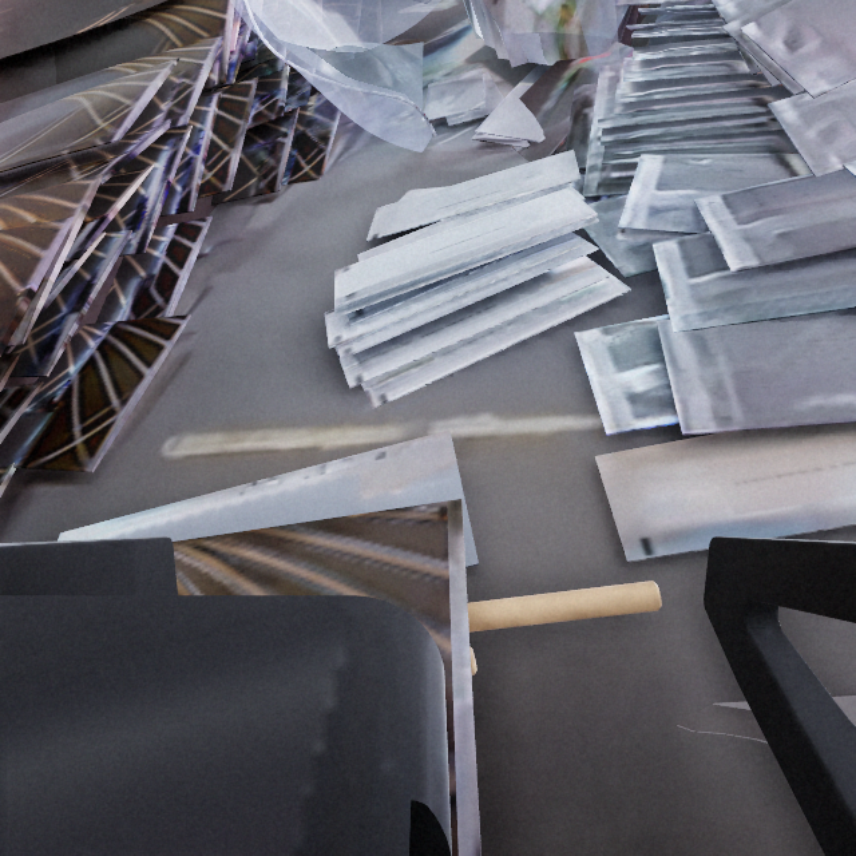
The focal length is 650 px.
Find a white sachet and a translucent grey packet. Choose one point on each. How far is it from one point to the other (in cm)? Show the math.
White sachet: pixel (425, 210), depth ≈ 28.6 cm
Translucent grey packet: pixel (777, 361), depth ≈ 16.9 cm
Gap across the image ≈ 12.2 cm
Depth gap = 28.6 − 16.9 = 11.7 cm
Distance = √(gap across the image² + depth gap²) = √(12.2² + 11.7²) = 16.9 cm
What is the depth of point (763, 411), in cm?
15.9
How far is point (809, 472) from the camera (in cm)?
14.8
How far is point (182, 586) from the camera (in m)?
0.129
